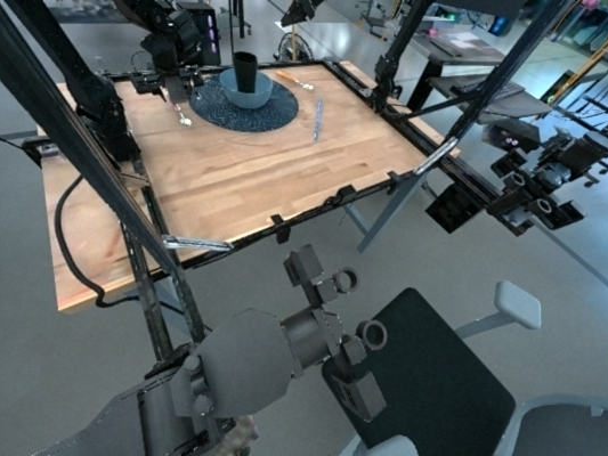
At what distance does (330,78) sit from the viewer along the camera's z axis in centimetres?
104.0

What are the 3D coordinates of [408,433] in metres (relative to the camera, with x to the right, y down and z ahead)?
(0.297, 0.578, 0.647)

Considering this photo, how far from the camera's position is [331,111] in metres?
0.889

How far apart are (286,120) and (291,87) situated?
0.788ft

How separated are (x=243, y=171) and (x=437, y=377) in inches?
34.54

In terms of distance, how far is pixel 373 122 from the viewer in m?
0.892

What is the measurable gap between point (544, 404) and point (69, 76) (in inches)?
54.83

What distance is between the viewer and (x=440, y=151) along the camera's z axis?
28.85 inches

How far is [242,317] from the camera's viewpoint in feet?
0.552

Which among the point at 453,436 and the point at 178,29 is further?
the point at 453,436

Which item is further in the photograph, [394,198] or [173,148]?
[394,198]

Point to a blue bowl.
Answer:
(265, 89)

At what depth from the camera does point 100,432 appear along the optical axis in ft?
0.605

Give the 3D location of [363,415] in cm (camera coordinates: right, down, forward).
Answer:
(5.9, 18.3, 22.7)

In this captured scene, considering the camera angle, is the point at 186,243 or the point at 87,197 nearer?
the point at 186,243

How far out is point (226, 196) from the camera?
590mm

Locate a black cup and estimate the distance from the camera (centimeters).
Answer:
(241,67), 71.4 centimeters

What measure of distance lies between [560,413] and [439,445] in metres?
0.324

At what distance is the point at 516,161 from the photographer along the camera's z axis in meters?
0.504
